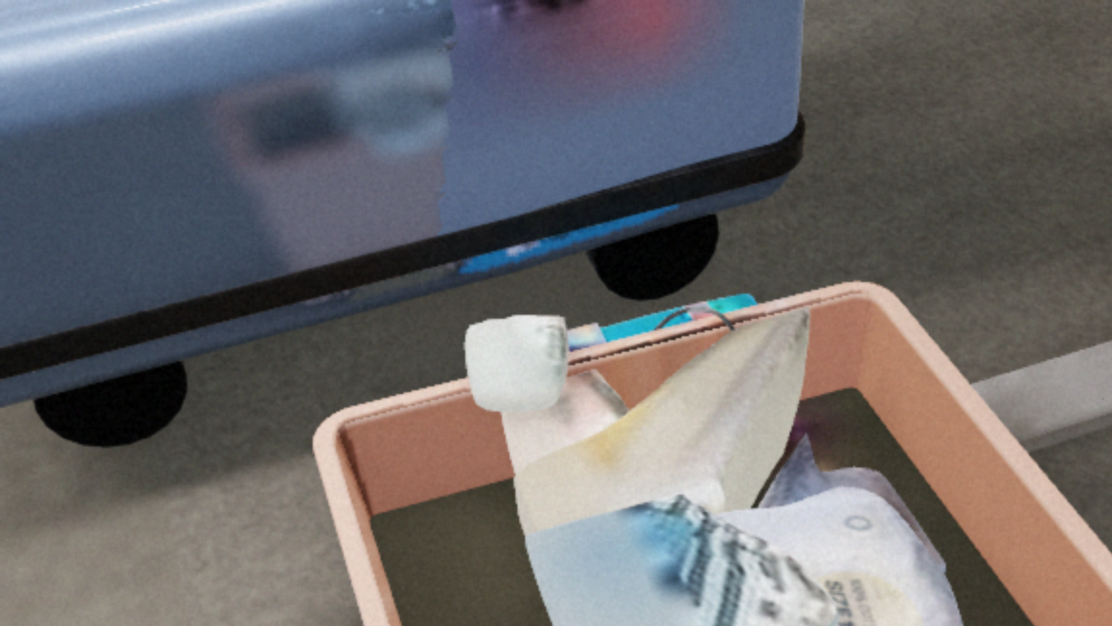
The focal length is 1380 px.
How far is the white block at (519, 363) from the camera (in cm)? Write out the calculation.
Real size ≈ 6.7 cm
Opposite edges: (467, 363), (567, 363)
Size in the image = 567 − 467 = 100 px
Distance from the camera = focal length × real size / size in the image = 1380 × 6.7 / 100 = 92.5 cm
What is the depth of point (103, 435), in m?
1.14
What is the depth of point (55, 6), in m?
0.92
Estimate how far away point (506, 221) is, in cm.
106.9
